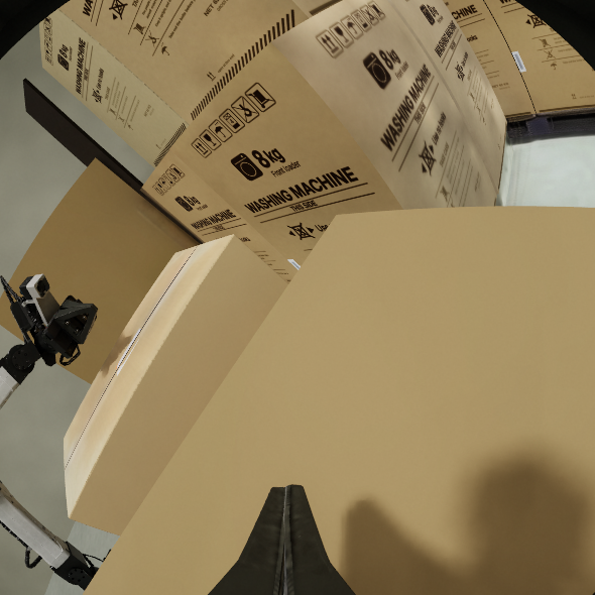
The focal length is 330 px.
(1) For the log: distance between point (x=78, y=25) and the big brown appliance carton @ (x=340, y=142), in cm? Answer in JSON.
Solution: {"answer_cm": 119.3}
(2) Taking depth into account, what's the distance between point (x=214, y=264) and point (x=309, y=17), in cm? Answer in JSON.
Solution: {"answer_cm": 61.4}
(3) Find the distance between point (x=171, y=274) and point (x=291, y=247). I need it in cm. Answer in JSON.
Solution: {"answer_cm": 64.9}
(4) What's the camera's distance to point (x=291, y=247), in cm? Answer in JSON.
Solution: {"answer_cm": 117.5}
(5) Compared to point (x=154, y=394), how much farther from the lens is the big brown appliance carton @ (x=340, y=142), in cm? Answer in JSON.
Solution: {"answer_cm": 25.1}
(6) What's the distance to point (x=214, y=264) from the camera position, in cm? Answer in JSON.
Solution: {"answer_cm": 44.3}
